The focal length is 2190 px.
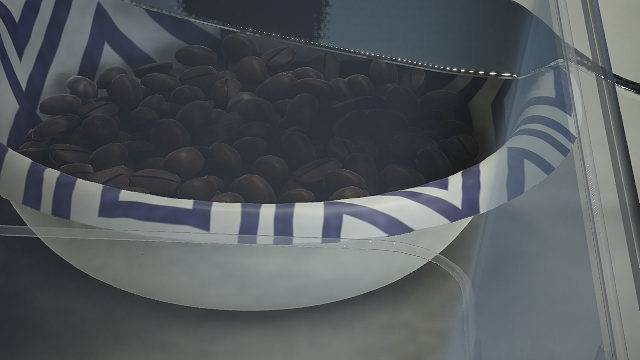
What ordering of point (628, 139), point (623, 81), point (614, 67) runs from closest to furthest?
point (623, 81) → point (628, 139) → point (614, 67)

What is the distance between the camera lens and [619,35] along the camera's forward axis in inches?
24.09

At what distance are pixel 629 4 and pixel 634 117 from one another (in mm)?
72

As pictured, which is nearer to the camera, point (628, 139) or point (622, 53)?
point (628, 139)

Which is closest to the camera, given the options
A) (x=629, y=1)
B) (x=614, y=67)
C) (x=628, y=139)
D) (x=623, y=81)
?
(x=623, y=81)

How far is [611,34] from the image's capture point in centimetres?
61.2

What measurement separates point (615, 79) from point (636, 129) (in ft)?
0.154

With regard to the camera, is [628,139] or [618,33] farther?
[618,33]

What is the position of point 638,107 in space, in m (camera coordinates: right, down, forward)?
(0.083, -0.019, 0.573)

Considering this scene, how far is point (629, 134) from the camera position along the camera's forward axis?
0.560 m

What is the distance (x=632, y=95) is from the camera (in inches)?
20.38

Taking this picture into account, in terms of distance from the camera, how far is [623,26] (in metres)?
0.617

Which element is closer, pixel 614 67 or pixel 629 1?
pixel 614 67

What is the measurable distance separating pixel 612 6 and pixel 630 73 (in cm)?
4.4

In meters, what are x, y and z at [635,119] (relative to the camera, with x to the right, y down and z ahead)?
(0.082, -0.016, 0.567)

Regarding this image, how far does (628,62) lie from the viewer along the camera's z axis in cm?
59.7

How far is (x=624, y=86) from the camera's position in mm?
517

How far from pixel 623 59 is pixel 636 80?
1.3 cm

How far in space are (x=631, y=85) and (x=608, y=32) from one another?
9.7cm

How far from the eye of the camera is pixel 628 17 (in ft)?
2.043

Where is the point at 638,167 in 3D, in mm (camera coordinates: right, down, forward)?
(79, -3, 544)

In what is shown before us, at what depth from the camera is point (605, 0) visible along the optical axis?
2.076 ft
